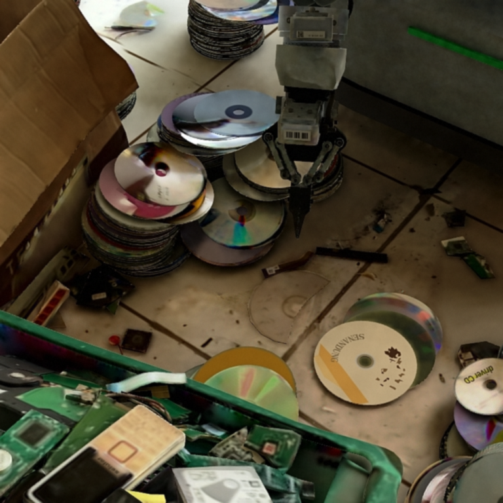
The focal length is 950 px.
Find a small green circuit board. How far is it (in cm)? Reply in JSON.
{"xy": [454, 249], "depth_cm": 123.0}
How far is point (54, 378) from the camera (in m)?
0.796
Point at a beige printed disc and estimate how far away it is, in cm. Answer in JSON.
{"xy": [352, 377], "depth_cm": 109.5}
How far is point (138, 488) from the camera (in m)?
0.710
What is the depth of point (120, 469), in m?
0.649
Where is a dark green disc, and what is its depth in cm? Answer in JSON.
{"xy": [390, 318], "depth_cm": 115.5}
